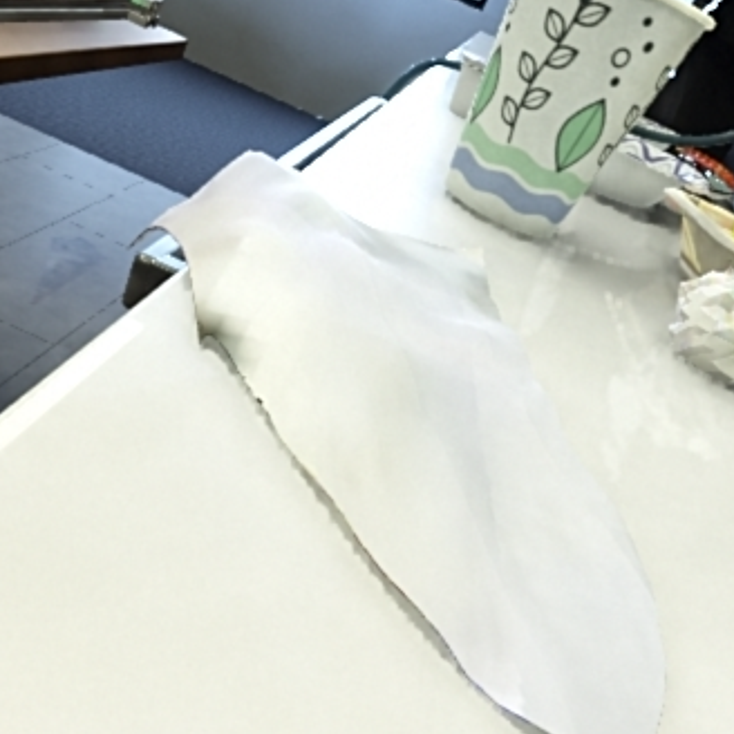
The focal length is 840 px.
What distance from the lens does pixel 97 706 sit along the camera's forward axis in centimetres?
9.8

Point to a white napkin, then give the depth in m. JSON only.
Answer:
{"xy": [421, 383], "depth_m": 0.199}

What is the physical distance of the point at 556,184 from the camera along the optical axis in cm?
37.7

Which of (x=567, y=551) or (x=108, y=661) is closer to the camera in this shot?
(x=108, y=661)

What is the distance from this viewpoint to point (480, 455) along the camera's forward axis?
0.610 feet

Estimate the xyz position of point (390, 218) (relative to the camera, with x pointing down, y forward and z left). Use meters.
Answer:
(-0.059, 0.330, -0.009)

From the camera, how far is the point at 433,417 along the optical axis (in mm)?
189

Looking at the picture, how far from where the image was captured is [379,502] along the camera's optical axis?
15.1 centimetres

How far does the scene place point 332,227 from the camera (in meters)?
0.259

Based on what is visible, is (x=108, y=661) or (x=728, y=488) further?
(x=728, y=488)

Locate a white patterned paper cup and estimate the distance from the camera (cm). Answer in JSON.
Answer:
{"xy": [535, 92], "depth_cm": 35.8}

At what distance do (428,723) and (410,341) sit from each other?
0.391 feet

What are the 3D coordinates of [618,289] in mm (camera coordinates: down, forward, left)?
(-34, 374, -111)

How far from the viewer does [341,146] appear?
0.405 metres

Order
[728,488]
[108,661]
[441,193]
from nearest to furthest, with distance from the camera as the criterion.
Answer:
[108,661] < [728,488] < [441,193]

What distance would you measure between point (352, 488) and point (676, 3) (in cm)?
27.1

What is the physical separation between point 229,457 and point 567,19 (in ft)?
0.883

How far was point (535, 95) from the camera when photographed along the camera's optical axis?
0.358 meters

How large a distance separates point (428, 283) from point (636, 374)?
77mm
